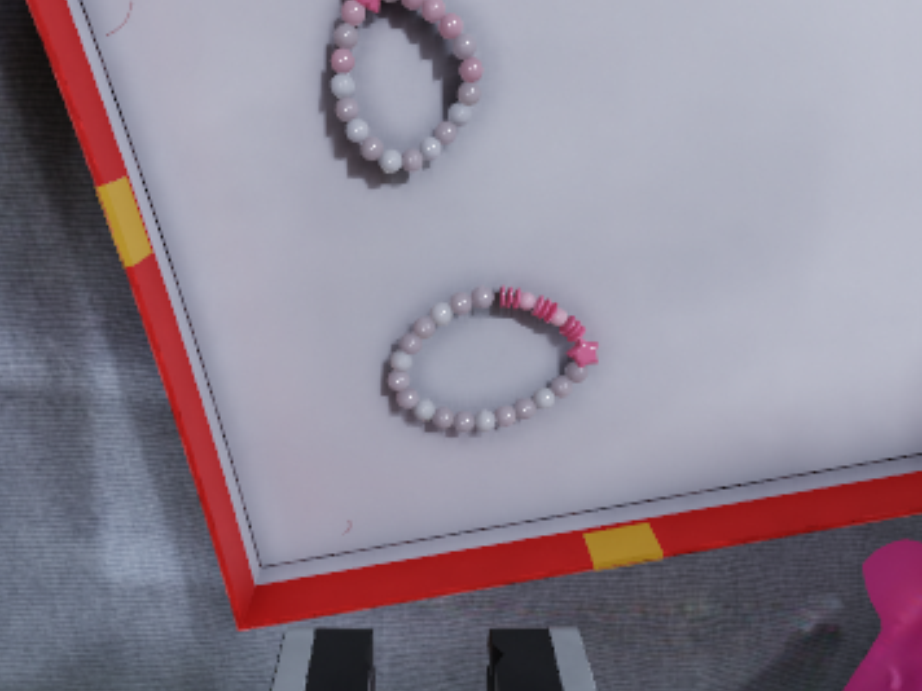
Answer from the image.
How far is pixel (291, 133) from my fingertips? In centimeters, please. Looks like 15.3 centimeters.
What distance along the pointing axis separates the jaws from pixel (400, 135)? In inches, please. Pixel (400, 135) is 5.0 inches ahead.
